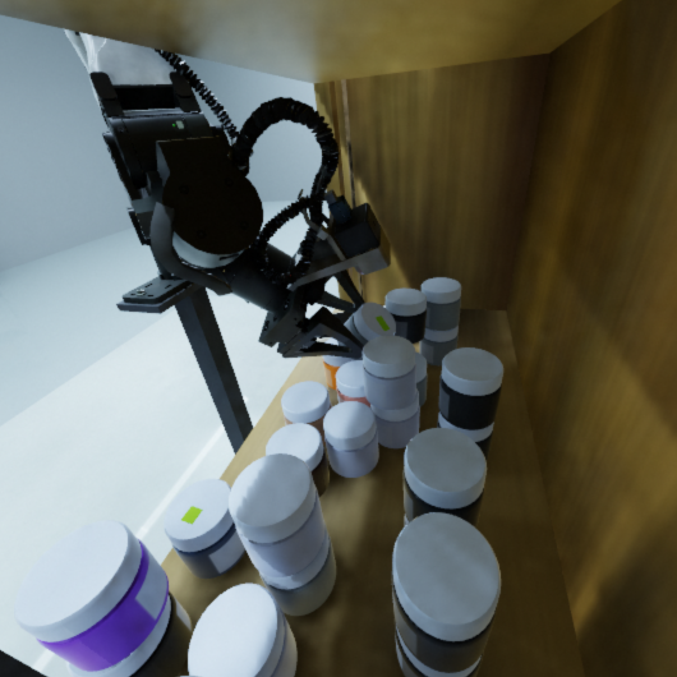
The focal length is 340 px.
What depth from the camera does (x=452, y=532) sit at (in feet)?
0.519

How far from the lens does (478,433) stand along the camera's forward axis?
0.889ft

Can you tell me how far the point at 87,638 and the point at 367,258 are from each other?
0.263 metres

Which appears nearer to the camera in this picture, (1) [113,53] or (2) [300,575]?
(2) [300,575]

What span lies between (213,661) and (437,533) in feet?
0.419

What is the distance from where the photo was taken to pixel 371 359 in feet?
0.920

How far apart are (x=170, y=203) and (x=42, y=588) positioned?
19.6 centimetres

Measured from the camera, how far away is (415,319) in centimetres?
36.4

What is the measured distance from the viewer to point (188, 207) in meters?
0.200

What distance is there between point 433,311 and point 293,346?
0.173 m

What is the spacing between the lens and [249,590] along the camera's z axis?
198mm

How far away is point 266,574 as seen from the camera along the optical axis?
0.657 ft

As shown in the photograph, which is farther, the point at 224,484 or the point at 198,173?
the point at 224,484

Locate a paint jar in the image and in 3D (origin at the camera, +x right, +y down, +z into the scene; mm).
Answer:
[403, 390], at (57, 44, 287)

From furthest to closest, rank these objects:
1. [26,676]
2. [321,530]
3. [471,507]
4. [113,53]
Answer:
[26,676] → [113,53] → [321,530] → [471,507]

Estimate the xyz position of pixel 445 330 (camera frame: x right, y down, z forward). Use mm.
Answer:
(130, -11, 394)

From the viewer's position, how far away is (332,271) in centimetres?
27.9

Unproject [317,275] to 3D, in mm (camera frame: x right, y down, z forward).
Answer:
(-16, -54, 282)
